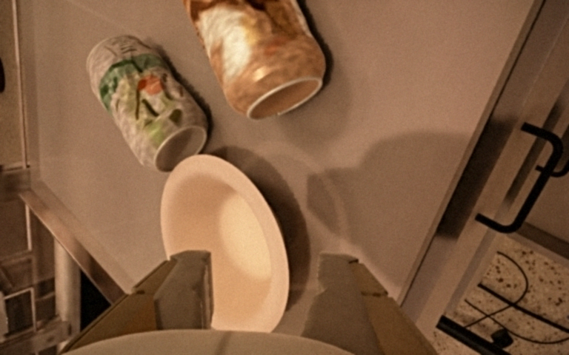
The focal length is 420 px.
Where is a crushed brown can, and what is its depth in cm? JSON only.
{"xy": [270, 55], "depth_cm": 22.6}
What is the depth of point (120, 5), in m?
0.406
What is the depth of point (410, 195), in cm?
24.6
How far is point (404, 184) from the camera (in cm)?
24.7
